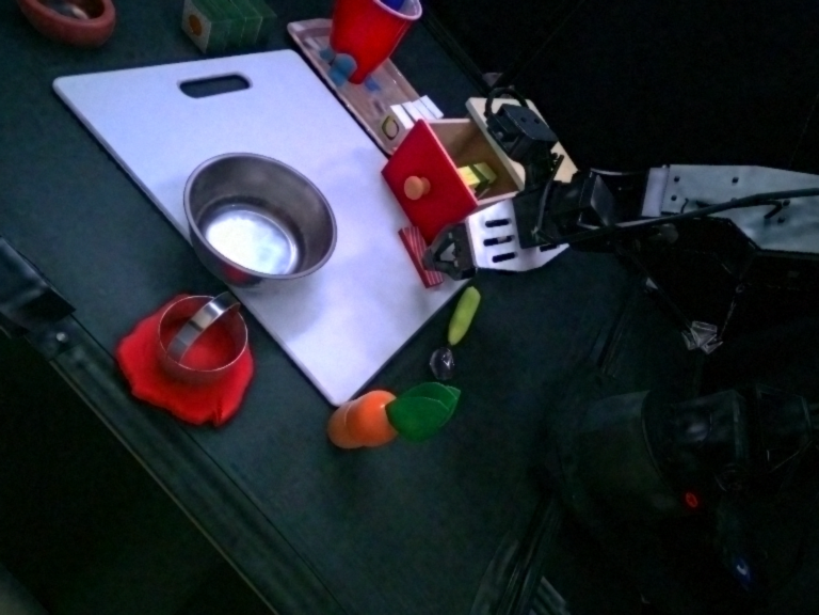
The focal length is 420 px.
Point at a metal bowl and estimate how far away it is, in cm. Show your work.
Position in the image: (245, 227)
Endpoints: (190, 234), (330, 206)
Size in pixels = √((330 - 190)² + (234 - 206)²) = 143 px
Real size ≈ 12.1 cm
Distance = focal length · real size / size in pixels = 420 · 12.1 / 143 = 35.5 cm
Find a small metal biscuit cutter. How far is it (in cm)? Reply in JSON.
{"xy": [210, 308], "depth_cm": 25.6}
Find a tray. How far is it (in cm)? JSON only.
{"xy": [390, 79], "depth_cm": 63.0}
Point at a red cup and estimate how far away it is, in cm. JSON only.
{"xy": [362, 45], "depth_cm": 51.8}
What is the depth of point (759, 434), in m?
0.369
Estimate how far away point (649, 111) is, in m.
0.671
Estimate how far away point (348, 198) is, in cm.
47.1
